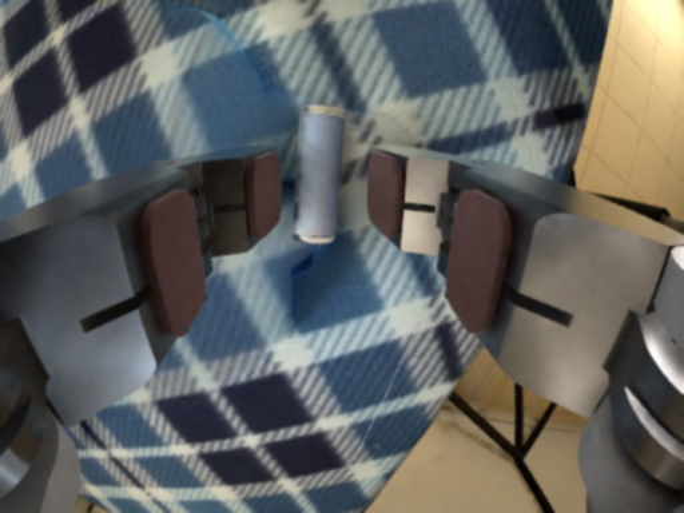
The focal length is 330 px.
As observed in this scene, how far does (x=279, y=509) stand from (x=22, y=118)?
37.3 cm

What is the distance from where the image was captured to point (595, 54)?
0.493 feet

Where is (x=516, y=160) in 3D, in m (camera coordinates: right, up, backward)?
(0.100, 0.055, -0.169)

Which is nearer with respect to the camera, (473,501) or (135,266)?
(135,266)

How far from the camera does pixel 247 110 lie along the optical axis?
0.503 ft

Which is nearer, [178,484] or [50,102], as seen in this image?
[50,102]

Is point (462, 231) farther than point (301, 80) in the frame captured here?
No

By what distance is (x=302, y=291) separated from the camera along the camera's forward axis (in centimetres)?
18.2

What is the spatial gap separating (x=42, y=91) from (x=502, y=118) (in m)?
0.285

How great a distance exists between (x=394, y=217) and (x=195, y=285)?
0.227 feet

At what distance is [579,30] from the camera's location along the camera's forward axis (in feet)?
0.477

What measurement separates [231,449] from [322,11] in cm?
29.0

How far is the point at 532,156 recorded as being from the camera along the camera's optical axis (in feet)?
0.553

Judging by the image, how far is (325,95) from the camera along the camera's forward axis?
15.4 cm

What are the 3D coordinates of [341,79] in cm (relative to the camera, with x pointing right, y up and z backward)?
(0.0, 8.9, -15.2)

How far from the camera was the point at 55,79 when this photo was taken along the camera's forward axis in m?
0.133

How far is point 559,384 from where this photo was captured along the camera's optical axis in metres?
0.051
